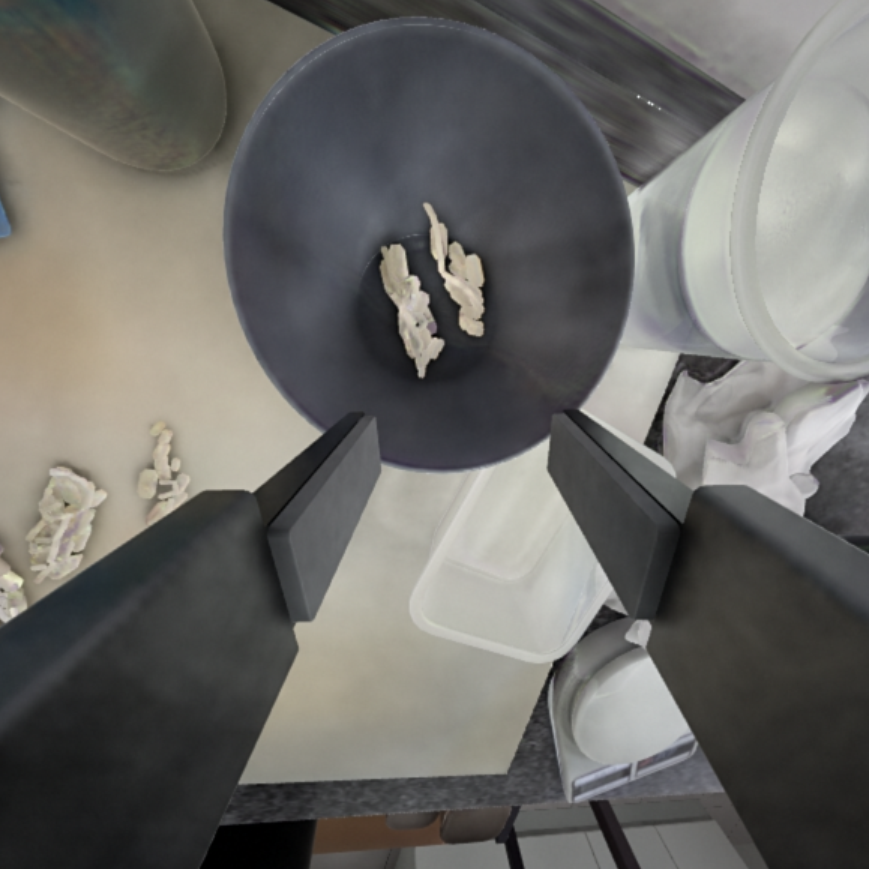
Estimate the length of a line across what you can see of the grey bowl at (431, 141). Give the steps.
Real size ≈ 14.2 cm
Opposite edges: (244, 337), (612, 154)
Size in the image = √((612 - 244)² + (337 - 154)²) = 411 px
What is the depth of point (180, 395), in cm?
17.9
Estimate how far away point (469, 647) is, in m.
0.263
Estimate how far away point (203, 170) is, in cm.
15.6
